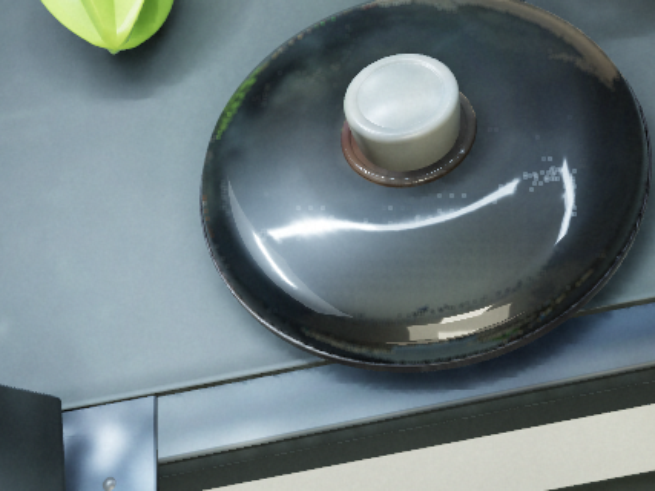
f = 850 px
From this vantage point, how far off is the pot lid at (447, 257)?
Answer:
0.187 meters
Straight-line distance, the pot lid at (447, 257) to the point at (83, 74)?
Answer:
0.142 meters
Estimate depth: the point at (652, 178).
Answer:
0.204 meters
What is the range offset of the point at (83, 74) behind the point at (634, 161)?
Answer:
0.075 meters
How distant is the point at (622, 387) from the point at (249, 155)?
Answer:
0.105 meters
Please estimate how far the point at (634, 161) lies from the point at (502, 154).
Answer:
0.030 meters
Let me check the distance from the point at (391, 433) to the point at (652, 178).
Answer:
0.088 meters
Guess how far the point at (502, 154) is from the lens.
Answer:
0.197 meters
